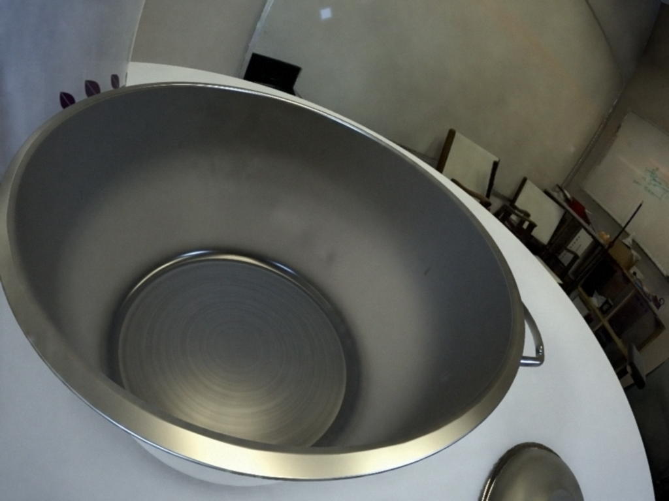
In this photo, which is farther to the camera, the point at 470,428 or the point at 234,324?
the point at 234,324

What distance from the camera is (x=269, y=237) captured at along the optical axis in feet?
0.38

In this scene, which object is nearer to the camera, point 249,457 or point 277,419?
point 249,457

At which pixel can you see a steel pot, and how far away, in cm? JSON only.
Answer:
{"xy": [223, 329], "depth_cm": 9.0}

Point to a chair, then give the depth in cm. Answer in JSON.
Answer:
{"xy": [526, 212], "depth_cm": 135.4}

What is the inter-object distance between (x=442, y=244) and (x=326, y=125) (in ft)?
0.17

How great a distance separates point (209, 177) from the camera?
8.9 cm

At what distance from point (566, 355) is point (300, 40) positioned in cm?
118.3

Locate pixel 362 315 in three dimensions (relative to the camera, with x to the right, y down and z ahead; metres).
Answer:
(0.010, 0.024, 0.105)

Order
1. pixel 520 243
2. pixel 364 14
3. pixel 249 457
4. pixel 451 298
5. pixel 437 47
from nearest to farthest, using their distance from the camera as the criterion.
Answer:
pixel 249 457 < pixel 451 298 < pixel 520 243 < pixel 364 14 < pixel 437 47

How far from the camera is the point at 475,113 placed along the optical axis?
128.0 centimetres

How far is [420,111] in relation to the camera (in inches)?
47.99

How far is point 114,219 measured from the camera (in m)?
0.06

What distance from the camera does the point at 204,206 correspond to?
96mm

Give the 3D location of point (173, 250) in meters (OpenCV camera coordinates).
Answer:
(-0.062, 0.000, 0.099)

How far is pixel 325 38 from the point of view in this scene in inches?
35.62

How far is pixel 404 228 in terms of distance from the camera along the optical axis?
8.8 centimetres

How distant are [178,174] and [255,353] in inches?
2.48

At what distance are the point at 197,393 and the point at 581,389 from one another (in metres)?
0.26
